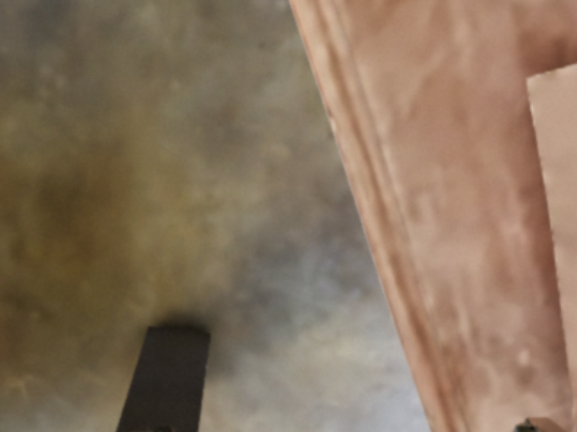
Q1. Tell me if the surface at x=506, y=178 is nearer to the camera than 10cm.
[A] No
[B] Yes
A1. A

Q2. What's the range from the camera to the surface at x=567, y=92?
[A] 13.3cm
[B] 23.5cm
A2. B

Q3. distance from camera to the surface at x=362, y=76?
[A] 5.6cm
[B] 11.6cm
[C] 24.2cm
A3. C

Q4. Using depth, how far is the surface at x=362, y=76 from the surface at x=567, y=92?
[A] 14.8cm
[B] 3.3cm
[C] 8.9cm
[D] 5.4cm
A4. D

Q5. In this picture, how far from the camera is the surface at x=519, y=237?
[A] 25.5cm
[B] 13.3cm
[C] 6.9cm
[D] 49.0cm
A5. A

